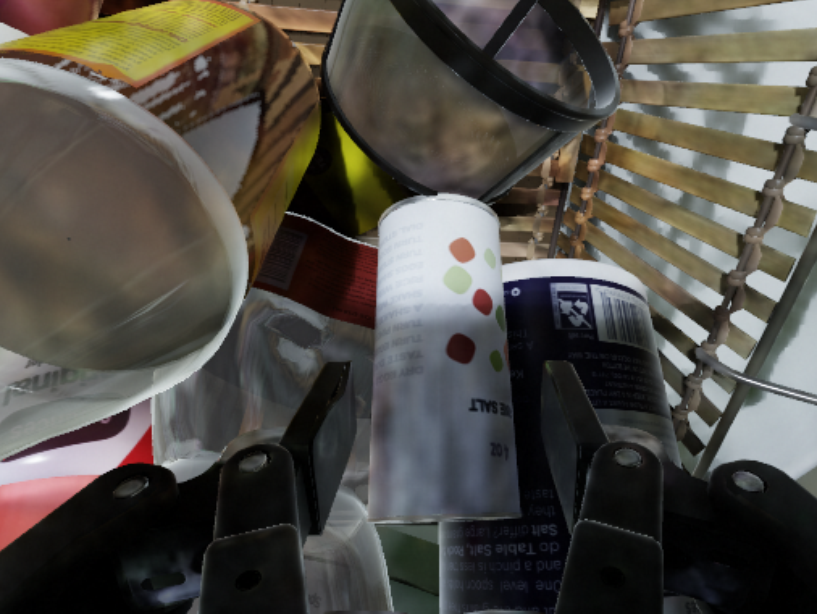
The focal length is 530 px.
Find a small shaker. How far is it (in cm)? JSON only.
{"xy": [451, 443], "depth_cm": 12.8}
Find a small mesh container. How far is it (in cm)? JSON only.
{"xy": [446, 71], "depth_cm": 12.8}
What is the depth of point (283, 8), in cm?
19.6
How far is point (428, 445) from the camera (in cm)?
12.8
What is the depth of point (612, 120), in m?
0.216
